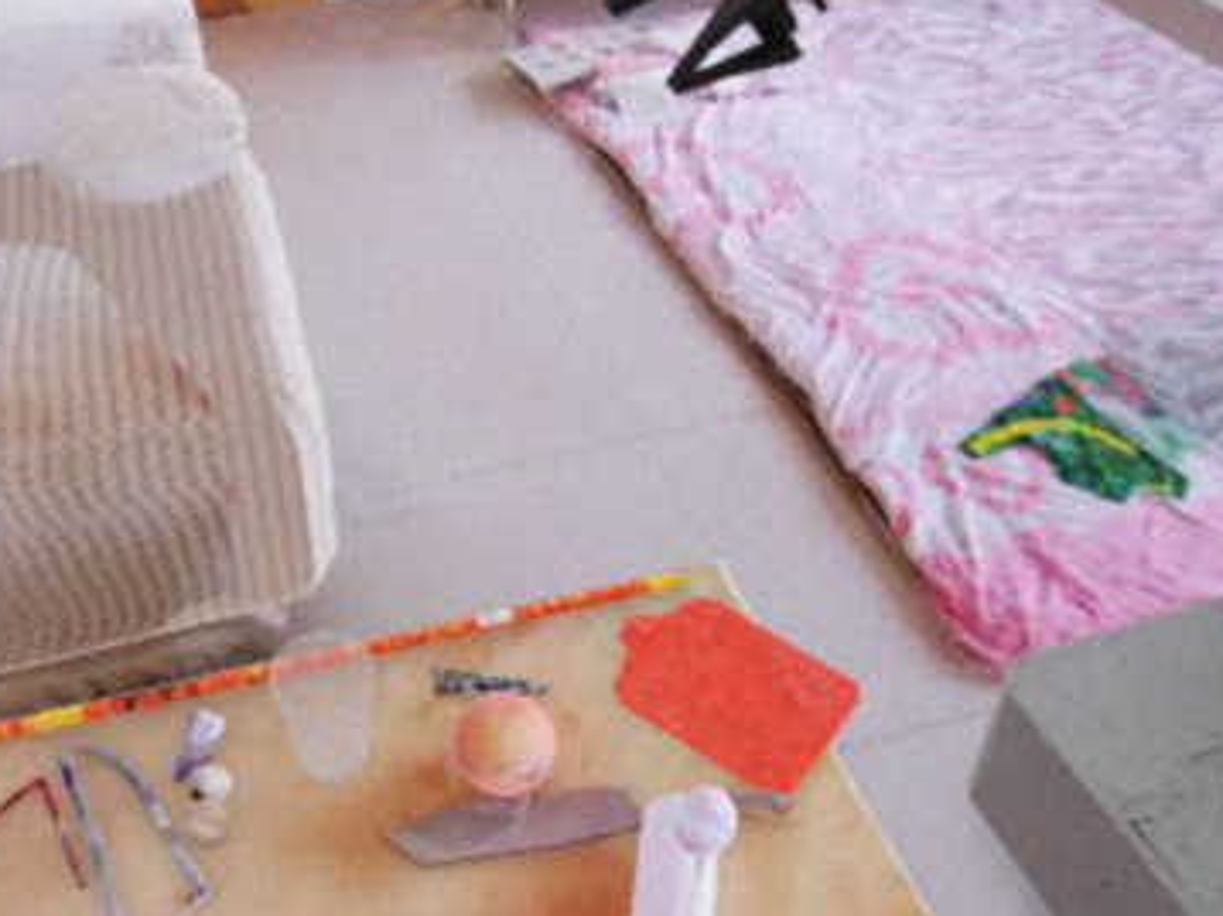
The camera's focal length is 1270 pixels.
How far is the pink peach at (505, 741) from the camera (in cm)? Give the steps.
Real size ~ 7.2 cm
Endpoints: (505, 691), (505, 795)
Size in pixels = 795 - 691 = 104 px
Distance = focal length * real size / size in pixels = 1270 * 7.2 / 104 = 87.9 cm
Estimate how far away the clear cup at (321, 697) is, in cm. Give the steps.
Real size ~ 11.0 cm
Endpoints: (321, 632), (321, 781)
Size in pixels = 781 - 632 = 149 px
Distance = focal length * real size / size in pixels = 1270 * 11.0 / 149 = 93.8 cm
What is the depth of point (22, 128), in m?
1.883
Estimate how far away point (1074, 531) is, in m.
1.734
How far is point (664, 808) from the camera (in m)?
0.876
